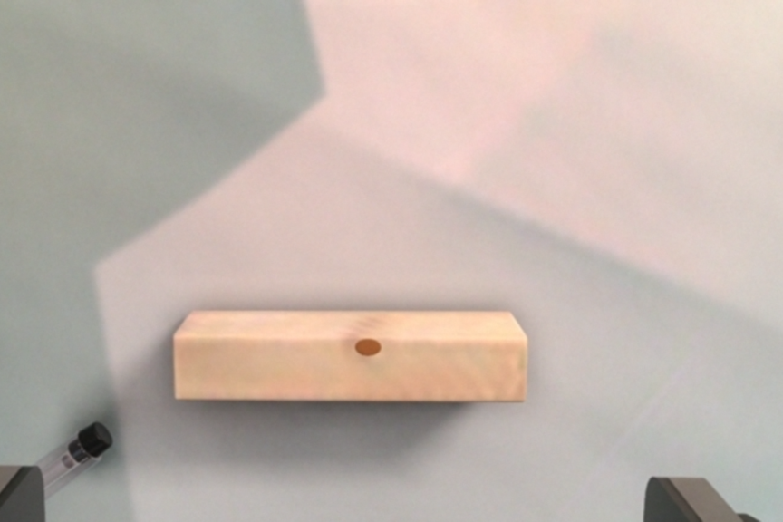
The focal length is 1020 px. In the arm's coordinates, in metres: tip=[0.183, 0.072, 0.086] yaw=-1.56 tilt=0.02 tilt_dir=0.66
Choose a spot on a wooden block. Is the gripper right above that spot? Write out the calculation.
Wooden block: pixel (225, 369)
Where the gripper would land: (347, 386)
Gap right in the image ≈ -0.026 m
Gap up in the image ≈ 0.003 m
Image right, in the arm's axes = (cos(yaw), sin(yaw)) = (cos(-1.56), sin(-1.56)) = (0.011, -1.000)
Image up, in the arm's axes = (-sin(yaw), cos(yaw)) = (1.000, 0.011)
Move = gap right · image right + gap up · image up = -0.026 · (0.011, -1.000) + 0.003 · (1.000, 0.011) = (0.003, 0.026) m
New position = tip + move = (0.183, 0.072) + (0.003, 0.026) = (0.186, 0.098) m
Distance to move = √(0.003² + 0.026²) = 0.026 m
Lined up (within 0.02 m)? 0.026 ≥ 0.02, so no
